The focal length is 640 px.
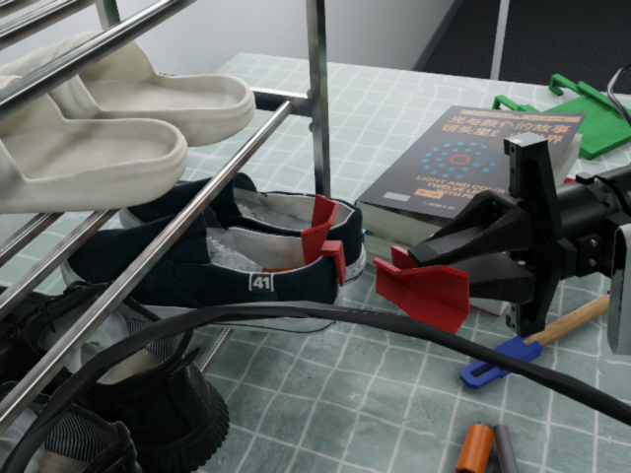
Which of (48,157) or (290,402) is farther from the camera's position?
(290,402)

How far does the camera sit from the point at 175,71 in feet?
3.534

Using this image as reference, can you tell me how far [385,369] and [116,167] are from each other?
317mm

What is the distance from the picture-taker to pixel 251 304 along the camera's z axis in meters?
0.131

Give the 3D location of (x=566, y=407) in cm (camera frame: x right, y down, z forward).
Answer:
(22.3, 15.2, 56.5)

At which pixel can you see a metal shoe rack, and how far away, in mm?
(147, 258), 414 mm

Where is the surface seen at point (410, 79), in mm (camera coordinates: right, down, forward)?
(171, -283, 1144)

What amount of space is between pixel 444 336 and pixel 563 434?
476mm

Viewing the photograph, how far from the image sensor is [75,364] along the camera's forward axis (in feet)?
1.514

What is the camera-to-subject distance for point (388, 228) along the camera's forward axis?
0.678 metres

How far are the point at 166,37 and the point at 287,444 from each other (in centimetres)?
73.4

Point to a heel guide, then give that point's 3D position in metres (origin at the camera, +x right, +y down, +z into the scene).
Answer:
(446, 308), at (0.079, 0.044, 0.386)

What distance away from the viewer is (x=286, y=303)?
0.433 ft

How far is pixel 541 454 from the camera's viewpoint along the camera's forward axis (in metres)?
0.527

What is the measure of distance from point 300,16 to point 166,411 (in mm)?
1298

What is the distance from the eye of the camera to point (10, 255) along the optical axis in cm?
43.0

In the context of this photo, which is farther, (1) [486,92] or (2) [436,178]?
(1) [486,92]

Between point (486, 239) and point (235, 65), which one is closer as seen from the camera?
point (486, 239)

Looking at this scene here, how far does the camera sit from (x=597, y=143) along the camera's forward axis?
92.4 cm
